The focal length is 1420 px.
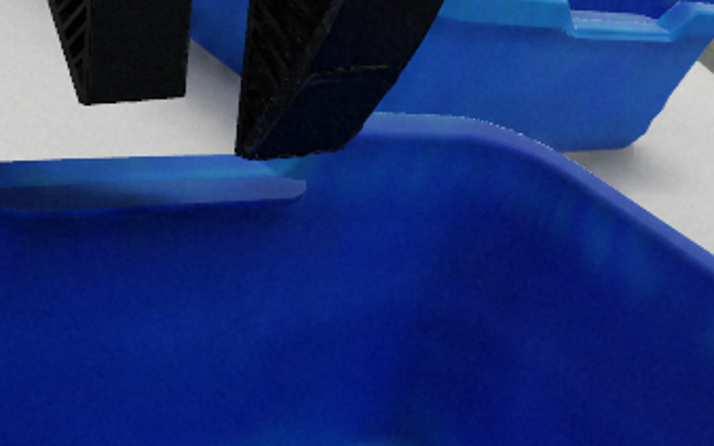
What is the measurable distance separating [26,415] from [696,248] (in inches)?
5.99

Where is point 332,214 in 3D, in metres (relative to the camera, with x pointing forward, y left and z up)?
(0.307, 0.005, 0.002)

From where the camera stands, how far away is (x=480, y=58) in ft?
1.65

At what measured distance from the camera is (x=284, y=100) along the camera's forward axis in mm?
246

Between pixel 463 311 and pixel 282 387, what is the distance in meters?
0.05

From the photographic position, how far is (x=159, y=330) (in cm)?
27.9

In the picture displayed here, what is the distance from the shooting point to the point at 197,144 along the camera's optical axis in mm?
476

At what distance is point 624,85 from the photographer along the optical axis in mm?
585

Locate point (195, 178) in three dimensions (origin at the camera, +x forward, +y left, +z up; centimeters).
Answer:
(27.9, 3.2, 0.9)

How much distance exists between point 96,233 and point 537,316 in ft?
0.39

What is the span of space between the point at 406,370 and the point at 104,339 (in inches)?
3.80

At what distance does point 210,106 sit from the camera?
51.0 cm

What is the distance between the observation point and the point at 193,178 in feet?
0.91

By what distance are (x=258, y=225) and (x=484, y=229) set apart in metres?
0.07

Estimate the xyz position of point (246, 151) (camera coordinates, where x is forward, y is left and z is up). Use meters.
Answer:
(0.254, 0.020, 0.013)

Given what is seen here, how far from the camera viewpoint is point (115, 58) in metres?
0.29

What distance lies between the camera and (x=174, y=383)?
0.944ft
